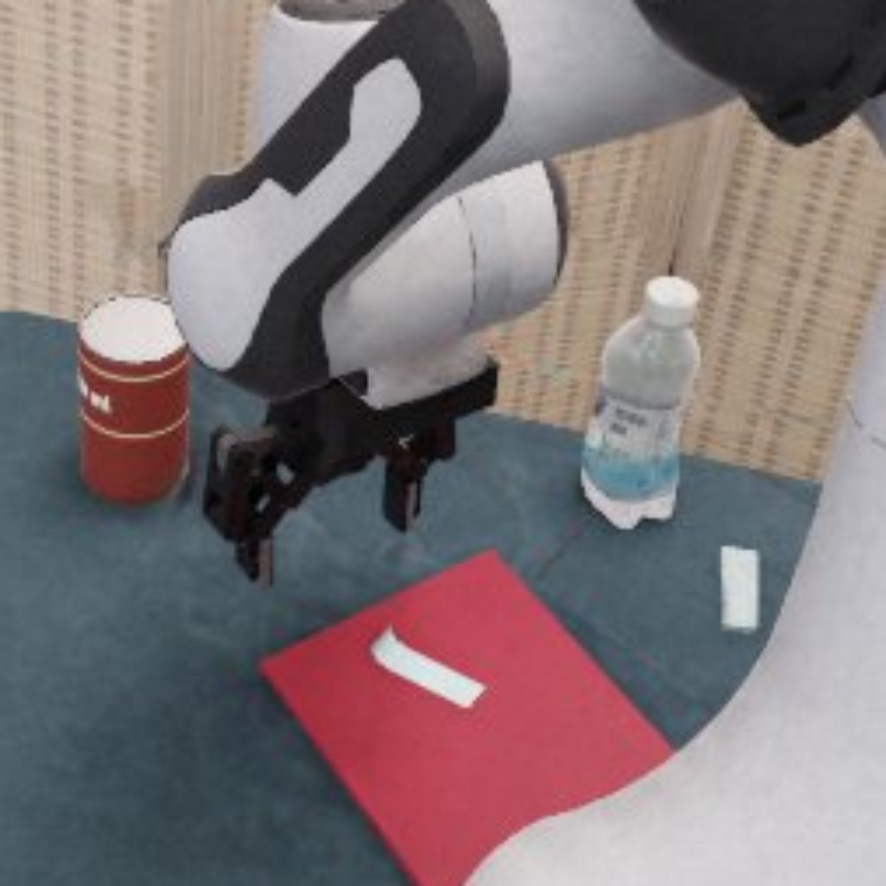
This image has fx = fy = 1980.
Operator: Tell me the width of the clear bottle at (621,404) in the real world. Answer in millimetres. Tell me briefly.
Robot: Close to 53 millimeters.
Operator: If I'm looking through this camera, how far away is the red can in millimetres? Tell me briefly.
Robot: Its depth is about 1166 millimeters.
